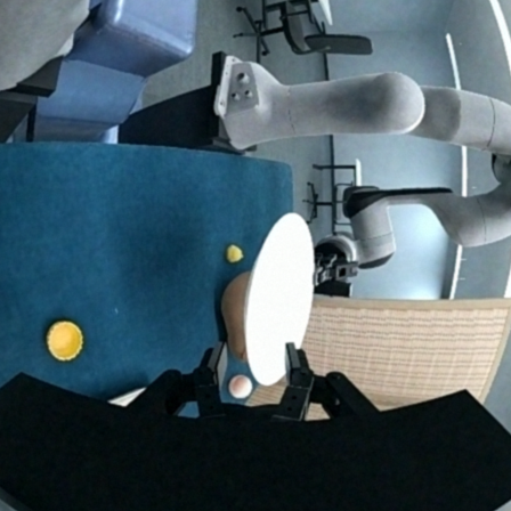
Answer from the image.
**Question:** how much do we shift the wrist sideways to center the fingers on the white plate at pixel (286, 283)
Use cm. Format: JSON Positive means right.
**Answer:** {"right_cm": 3.5}

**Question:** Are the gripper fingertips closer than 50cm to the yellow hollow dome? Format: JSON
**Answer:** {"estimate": true}

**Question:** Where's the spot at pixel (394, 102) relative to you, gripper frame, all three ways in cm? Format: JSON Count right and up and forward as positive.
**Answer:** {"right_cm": 19.6, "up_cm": 26.8, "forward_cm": 17.0}

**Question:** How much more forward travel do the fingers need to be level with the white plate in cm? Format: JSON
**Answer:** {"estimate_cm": 15.4}

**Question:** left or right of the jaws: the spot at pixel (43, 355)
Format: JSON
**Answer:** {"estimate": "left"}

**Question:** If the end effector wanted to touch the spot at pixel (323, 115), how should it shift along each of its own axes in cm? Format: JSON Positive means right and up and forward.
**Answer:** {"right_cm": 11.3, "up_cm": 27.7, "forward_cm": 29.0}

